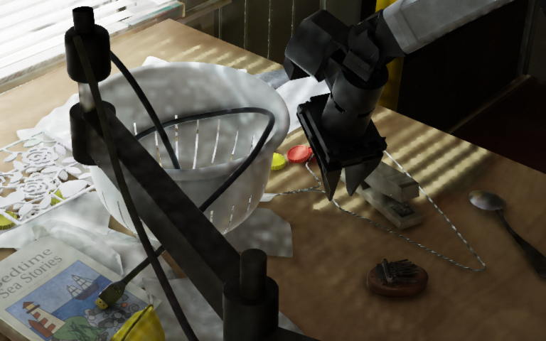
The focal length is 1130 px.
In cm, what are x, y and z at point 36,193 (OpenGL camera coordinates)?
(-29.2, -2.9, -139.7)

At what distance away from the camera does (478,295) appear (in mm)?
1328

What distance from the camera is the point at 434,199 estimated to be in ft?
4.894

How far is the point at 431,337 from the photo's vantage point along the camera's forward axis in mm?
1262

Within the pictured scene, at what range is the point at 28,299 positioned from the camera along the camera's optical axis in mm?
1255

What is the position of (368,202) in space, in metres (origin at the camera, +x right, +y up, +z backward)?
(0.125, -0.042, -1.480)

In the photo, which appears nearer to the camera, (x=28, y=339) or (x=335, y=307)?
(x=28, y=339)

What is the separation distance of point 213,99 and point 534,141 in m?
1.761

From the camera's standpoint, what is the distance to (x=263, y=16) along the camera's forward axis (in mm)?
2237

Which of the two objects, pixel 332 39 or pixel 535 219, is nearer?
pixel 332 39

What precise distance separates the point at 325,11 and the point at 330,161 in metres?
0.182

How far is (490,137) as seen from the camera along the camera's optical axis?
9.971 feet

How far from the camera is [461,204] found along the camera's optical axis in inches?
58.38

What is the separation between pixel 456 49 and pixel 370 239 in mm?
1604

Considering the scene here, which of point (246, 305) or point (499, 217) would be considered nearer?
point (246, 305)

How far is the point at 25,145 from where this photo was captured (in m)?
1.487

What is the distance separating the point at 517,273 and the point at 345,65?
0.334 m
